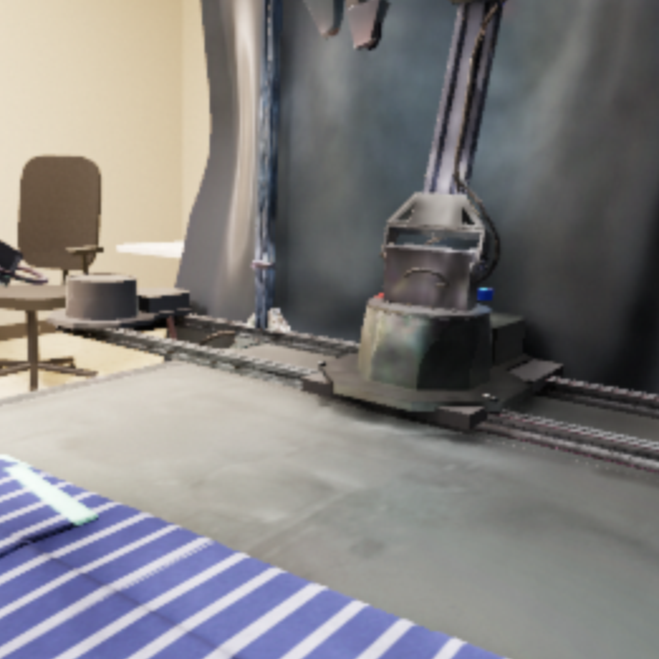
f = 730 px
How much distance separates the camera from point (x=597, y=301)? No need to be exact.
about 0.83 m
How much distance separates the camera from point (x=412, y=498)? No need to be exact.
about 0.53 m
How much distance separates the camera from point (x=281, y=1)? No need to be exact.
about 0.98 m
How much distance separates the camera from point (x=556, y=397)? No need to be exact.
about 0.82 m
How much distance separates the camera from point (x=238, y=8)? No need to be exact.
about 1.07 m
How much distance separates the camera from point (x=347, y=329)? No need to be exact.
about 1.00 m
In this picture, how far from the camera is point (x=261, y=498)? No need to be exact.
about 0.51 m
